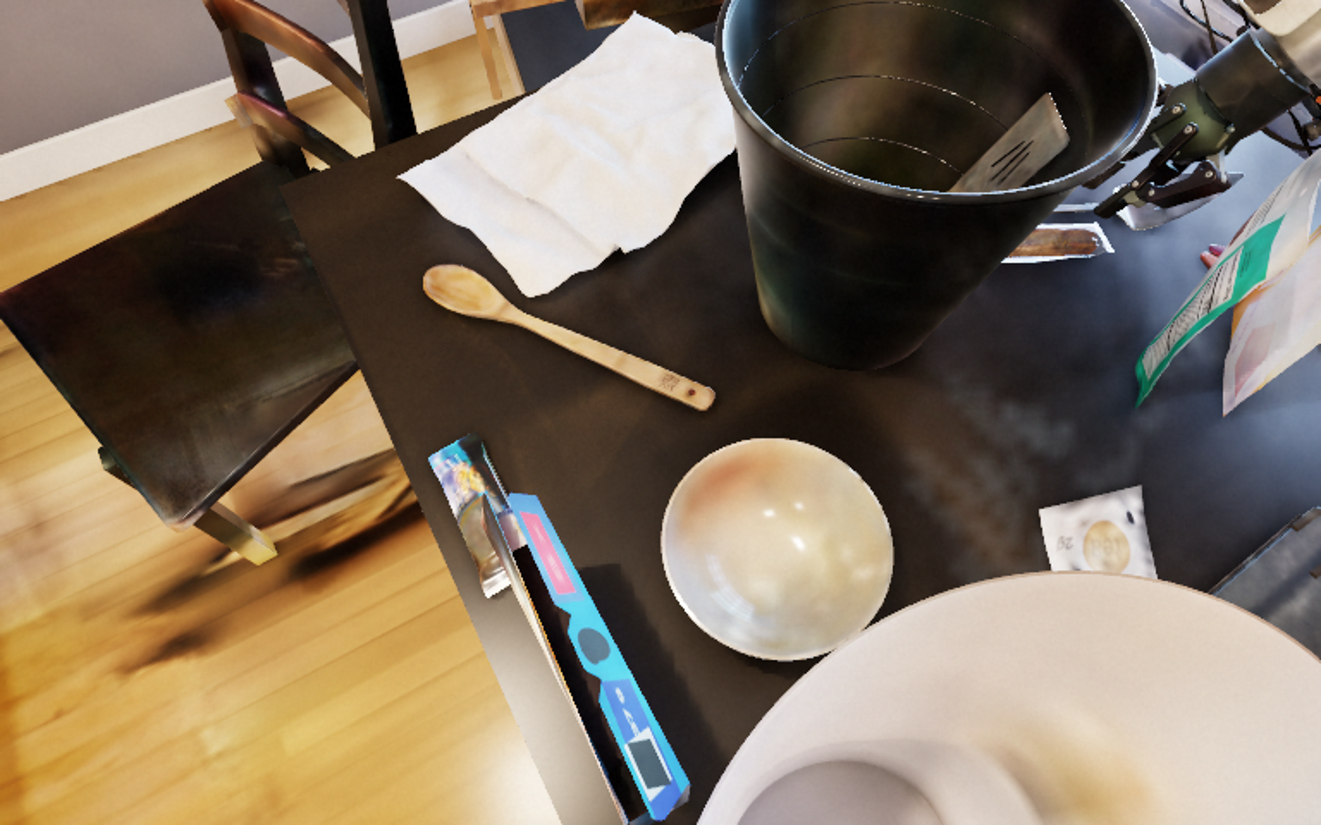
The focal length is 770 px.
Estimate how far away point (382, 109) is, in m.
0.871
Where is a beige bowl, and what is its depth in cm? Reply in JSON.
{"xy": [759, 550], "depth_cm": 60.8}
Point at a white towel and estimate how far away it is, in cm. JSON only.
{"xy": [537, 179], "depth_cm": 77.7}
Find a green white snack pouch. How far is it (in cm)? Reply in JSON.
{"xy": [1289, 232], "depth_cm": 51.9}
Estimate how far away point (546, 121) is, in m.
0.821
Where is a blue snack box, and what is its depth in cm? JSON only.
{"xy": [642, 769], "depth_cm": 39.5}
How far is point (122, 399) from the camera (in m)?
1.039
